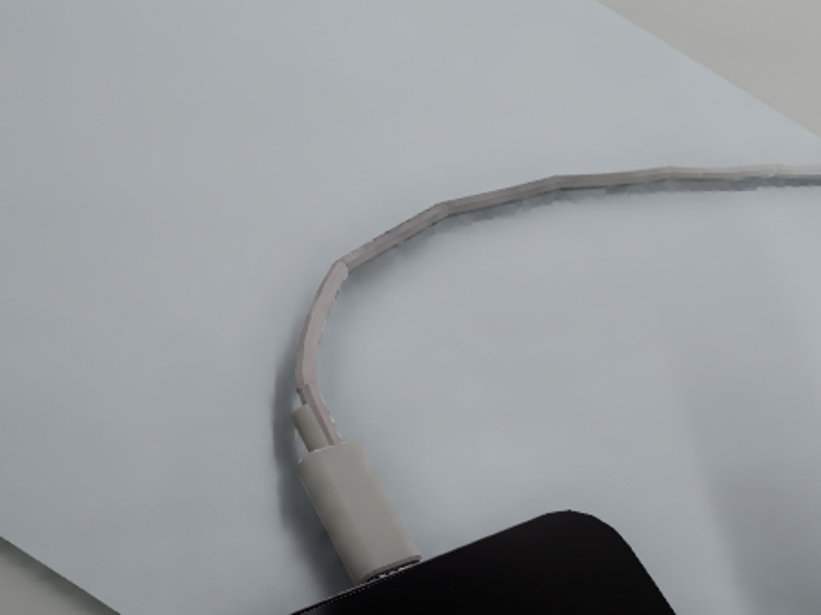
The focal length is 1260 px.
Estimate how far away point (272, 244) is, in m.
0.228
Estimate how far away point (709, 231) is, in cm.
27.9
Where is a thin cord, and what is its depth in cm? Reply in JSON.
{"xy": [406, 231], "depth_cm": 23.4}
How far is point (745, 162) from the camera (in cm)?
30.3
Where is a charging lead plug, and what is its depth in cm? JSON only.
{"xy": [344, 499], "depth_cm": 18.3}
